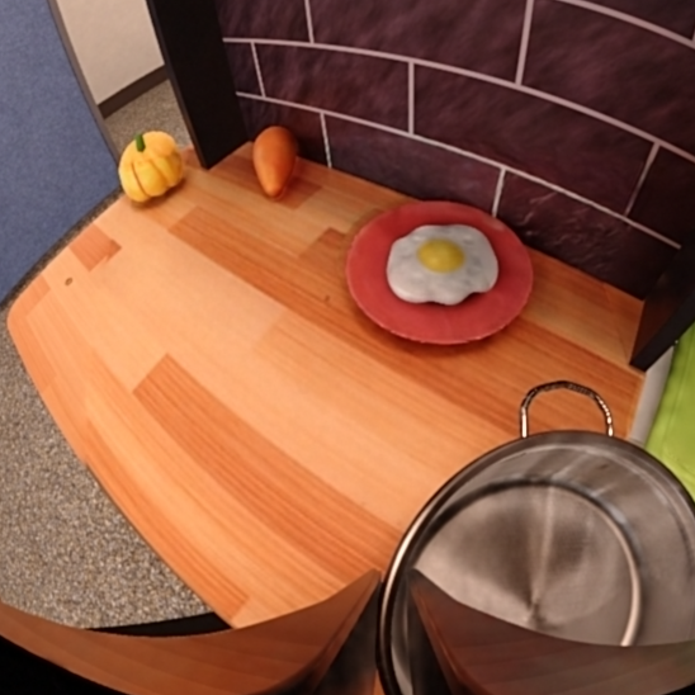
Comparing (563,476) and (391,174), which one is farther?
(391,174)

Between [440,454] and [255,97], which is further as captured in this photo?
[255,97]

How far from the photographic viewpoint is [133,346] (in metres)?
0.207

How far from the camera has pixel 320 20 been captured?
166 millimetres

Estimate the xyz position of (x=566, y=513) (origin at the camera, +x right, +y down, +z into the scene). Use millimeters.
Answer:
(68, 56, 109)

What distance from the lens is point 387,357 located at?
186mm

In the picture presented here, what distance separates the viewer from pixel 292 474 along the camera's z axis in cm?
16.4

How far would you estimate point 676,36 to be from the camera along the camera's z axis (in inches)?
2.91

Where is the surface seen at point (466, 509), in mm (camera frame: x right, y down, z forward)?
(34, 50, 111)

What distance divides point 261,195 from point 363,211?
0.244 feet

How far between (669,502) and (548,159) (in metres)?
0.155

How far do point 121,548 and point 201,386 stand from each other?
70.3cm

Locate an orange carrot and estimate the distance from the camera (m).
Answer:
[270, 164], 0.243 m

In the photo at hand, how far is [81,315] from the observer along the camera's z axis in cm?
22.4

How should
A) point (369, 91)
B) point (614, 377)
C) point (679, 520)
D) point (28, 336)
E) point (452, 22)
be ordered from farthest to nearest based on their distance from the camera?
point (28, 336) → point (369, 91) → point (614, 377) → point (452, 22) → point (679, 520)

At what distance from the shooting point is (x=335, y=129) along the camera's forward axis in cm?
23.0

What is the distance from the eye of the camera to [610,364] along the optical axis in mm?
166

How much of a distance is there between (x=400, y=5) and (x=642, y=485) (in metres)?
0.216
